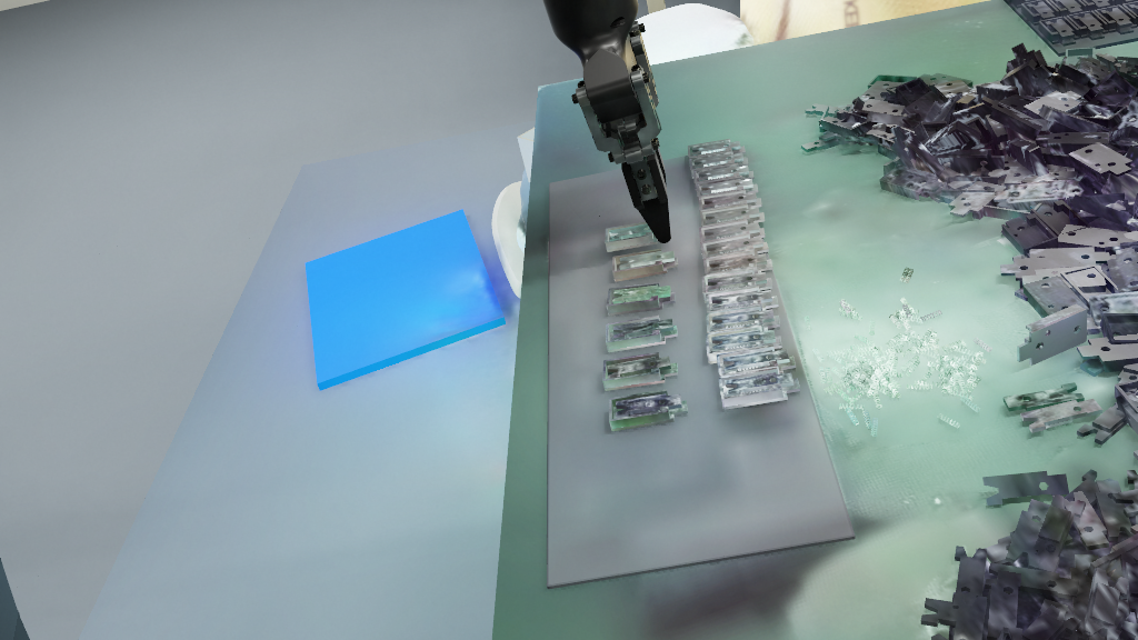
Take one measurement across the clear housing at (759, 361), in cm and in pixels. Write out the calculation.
True span ~ 3.9 cm
Edge pixels: (717, 368), (793, 356)
Span in pixels = sqrt((793 - 717)**2 + (368 - 356)**2) = 77 px
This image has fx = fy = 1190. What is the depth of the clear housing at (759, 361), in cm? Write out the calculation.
Distance = focal length * true span / span in pixels = 1190 * 3.9 / 77 = 60.3 cm
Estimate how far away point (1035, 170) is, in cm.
68.2
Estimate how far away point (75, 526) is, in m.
1.812
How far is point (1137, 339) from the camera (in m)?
0.545
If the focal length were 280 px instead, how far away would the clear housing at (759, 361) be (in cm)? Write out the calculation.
Distance = focal length * true span / span in pixels = 280 * 3.9 / 77 = 14.2 cm
